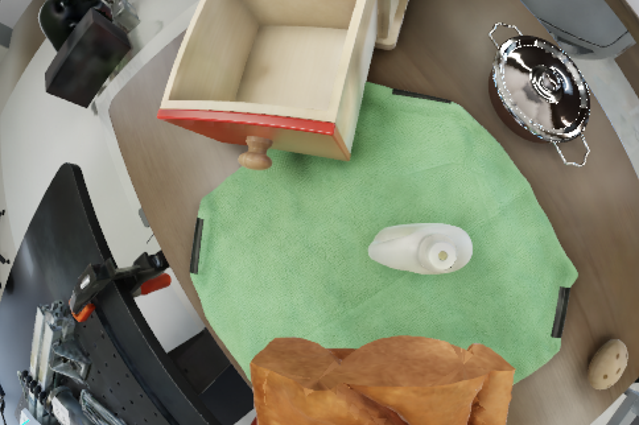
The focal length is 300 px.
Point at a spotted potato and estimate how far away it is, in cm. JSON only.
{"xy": [610, 360], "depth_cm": 20.3}
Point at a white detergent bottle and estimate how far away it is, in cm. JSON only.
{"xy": [446, 250], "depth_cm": 13.2}
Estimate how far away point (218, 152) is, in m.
0.233
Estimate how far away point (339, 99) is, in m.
0.138
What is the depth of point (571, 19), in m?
0.420
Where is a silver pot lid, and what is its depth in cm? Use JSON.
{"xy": [536, 65], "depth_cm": 19.2}
